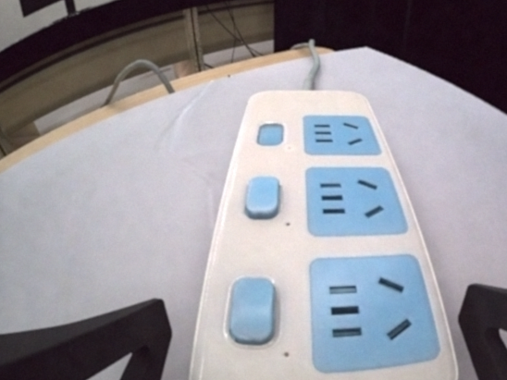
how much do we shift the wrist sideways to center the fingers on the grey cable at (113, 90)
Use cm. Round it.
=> left by 22 centimeters
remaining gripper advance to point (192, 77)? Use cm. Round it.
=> 30 centimeters
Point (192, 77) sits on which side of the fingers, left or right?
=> left
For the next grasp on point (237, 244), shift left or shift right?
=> left
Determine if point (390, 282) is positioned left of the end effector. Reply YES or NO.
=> NO
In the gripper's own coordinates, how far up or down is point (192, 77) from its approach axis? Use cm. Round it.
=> up by 12 centimeters
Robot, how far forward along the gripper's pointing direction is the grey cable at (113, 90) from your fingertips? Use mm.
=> 234 millimeters
